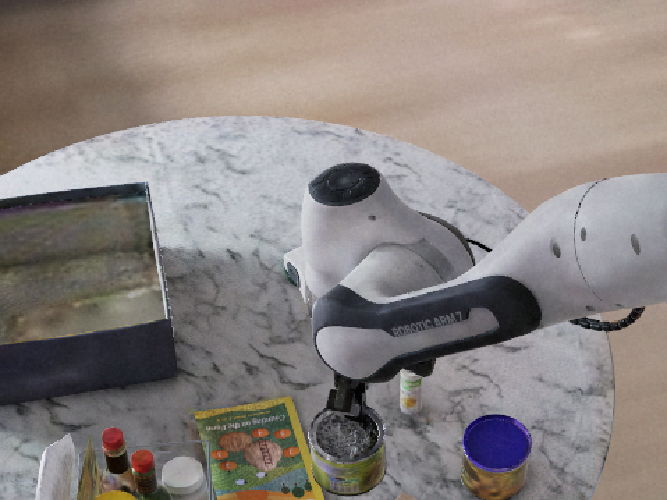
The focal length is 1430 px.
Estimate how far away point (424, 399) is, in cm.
192.0
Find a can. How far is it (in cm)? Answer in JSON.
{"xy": [511, 486], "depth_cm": 180.3}
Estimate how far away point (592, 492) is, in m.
1.840
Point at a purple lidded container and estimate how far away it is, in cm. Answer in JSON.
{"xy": [501, 447], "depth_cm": 179.1}
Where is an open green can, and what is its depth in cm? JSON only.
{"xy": [350, 447], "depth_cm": 159.9}
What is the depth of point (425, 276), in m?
1.327
